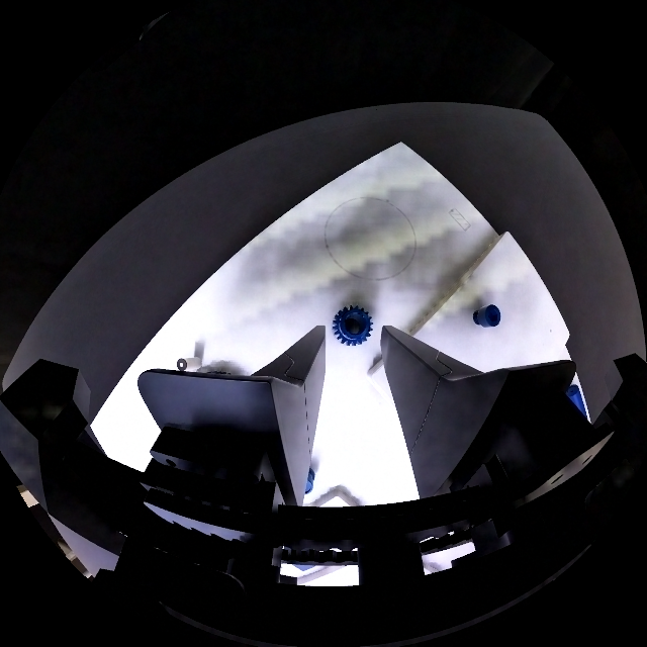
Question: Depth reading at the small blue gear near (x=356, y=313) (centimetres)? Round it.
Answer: 12 cm

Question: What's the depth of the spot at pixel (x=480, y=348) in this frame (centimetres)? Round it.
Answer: 12 cm

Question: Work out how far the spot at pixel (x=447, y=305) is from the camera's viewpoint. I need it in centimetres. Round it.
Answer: 13 cm

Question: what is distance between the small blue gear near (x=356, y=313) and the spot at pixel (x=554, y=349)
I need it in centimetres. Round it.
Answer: 16 cm

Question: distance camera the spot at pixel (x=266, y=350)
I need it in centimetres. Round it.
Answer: 14 cm

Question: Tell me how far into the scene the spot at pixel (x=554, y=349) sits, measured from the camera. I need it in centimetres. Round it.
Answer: 12 cm

